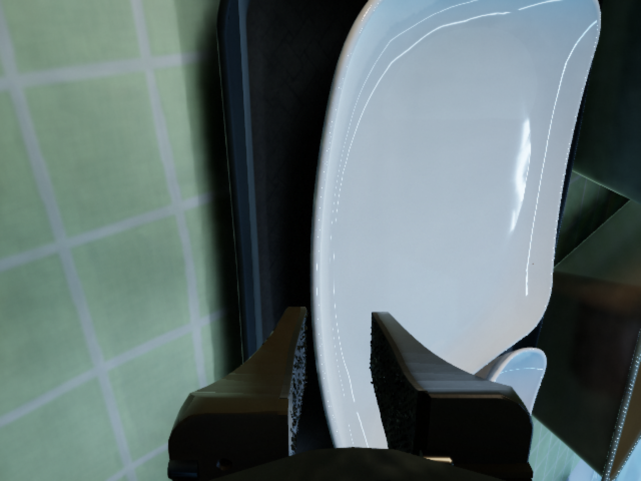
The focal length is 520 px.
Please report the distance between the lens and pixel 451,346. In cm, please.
The z-distance from the camera to pixel 451,346 is 34.0 centimeters.
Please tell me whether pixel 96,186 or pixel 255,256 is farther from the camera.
Checking pixel 96,186 against pixel 255,256, the farther from the camera turns out to be pixel 255,256.
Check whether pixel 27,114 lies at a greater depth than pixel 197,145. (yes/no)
No
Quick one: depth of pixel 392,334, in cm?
Pixel 392,334 lies at roughly 15.2 centimeters from the camera.
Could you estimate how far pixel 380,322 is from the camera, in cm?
Seen from the camera, pixel 380,322 lies at a depth of 16.1 centimeters.
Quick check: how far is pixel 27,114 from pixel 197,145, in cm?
A string stretched from pixel 27,114 to pixel 197,145 would measure 5.4 centimeters.
